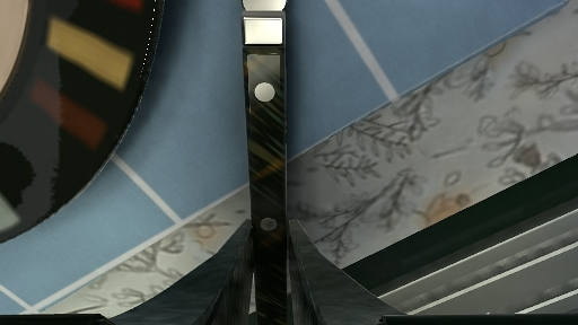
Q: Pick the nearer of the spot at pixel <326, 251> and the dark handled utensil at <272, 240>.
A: The dark handled utensil at <272, 240>.
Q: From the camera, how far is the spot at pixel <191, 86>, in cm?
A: Roughly 12.0 cm.
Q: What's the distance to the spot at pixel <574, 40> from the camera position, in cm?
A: Roughly 11.9 cm.
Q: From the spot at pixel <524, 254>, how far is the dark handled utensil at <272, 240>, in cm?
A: Roughly 12.0 cm.
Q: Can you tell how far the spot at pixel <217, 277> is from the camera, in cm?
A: Roughly 8.9 cm.
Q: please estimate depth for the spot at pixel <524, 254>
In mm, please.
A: Roughly 182 mm.
